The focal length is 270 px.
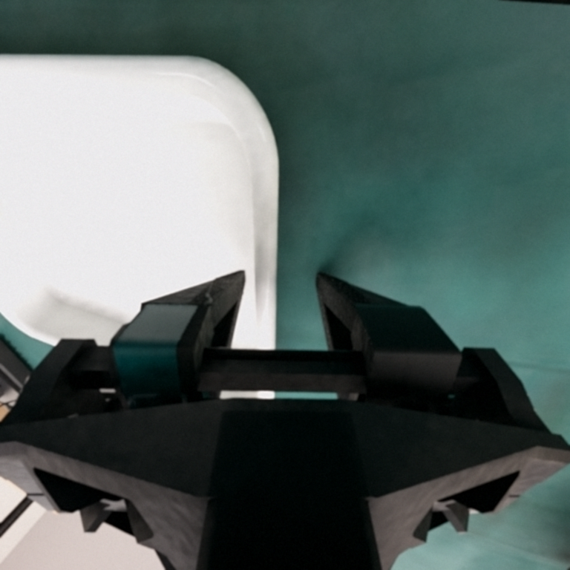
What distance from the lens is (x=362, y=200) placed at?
13.9 centimetres

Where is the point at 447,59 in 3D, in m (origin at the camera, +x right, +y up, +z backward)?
(0.060, 0.083, -0.101)

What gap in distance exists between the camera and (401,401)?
0.283 ft

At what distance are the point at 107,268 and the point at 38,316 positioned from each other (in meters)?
0.118

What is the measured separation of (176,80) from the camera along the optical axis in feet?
0.318

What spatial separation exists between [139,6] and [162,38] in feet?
0.048

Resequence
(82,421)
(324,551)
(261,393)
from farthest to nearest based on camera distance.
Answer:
1. (261,393)
2. (82,421)
3. (324,551)

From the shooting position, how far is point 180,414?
0.201ft

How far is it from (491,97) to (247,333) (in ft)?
0.642

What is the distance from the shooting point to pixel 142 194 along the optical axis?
18.2 cm

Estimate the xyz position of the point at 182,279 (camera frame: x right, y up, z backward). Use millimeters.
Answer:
(-81, 4, -215)

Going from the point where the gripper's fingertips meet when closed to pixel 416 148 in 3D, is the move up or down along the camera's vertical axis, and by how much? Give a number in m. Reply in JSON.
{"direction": "up", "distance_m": 0.055}

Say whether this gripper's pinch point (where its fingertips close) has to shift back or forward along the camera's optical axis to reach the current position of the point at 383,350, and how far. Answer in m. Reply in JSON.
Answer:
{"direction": "back", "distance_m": 0.088}

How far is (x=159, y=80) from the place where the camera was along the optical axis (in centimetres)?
9.9

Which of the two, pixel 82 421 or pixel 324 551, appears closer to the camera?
pixel 324 551

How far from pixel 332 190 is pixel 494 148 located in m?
0.067

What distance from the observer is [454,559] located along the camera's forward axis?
322 millimetres

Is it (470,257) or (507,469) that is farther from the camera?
(470,257)

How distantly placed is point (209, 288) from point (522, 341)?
0.552ft

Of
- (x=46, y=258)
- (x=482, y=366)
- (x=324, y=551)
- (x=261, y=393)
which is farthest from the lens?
(x=46, y=258)

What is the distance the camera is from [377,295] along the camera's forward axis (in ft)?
0.394

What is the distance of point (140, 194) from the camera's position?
0.600ft

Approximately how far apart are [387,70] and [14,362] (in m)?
0.647

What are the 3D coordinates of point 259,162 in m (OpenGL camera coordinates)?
(-0.010, 0.046, -0.102)

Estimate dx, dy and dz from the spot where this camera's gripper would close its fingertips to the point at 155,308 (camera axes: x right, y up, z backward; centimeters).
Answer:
(-4.2, -1.3, 7.5)

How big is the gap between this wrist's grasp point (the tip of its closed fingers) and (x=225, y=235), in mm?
46
